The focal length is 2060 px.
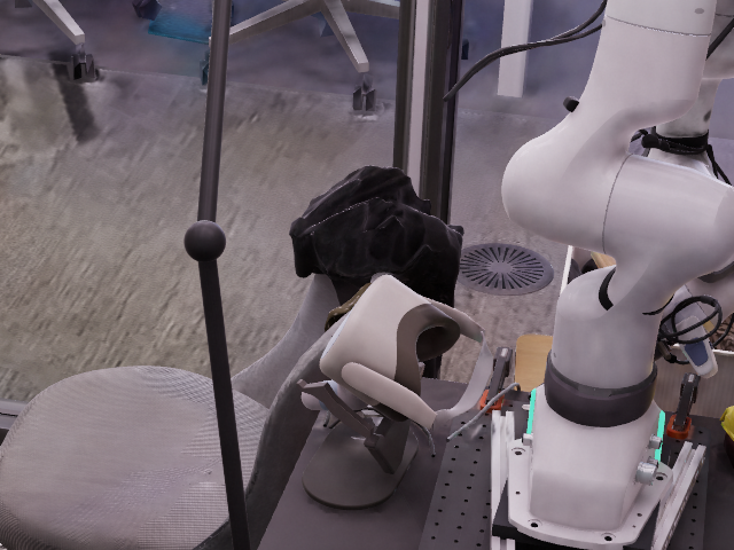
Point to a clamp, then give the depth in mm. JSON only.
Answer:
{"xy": [682, 408], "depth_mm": 2452}

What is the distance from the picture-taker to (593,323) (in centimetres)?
216.6

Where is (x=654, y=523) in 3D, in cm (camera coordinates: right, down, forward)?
(31.0, 26.8, 222.3)

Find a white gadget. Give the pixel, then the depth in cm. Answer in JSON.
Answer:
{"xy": [377, 328], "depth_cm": 222.7}

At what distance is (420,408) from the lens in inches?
86.27

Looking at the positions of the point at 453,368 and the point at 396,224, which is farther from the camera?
the point at 453,368

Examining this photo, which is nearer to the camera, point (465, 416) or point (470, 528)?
point (470, 528)

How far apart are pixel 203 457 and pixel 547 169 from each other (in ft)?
3.36

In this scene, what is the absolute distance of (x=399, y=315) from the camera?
89.14 inches

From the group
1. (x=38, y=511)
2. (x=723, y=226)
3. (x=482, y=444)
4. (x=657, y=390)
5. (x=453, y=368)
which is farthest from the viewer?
(x=453, y=368)

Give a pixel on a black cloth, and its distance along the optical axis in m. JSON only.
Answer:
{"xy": [360, 221], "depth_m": 2.786}

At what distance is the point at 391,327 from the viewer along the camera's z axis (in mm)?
2241

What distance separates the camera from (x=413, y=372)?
7.258ft

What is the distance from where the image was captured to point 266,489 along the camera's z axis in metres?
2.73

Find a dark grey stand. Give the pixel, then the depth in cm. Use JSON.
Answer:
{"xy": [361, 478], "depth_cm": 234.3}

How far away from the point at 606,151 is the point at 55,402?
1251mm

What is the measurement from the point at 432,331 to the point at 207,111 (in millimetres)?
487

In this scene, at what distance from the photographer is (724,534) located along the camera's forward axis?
7.536 feet

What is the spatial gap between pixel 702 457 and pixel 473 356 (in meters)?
1.78

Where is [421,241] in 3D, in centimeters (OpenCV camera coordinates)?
(7.3, -4.6, 277.7)

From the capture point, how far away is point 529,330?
13.874 ft
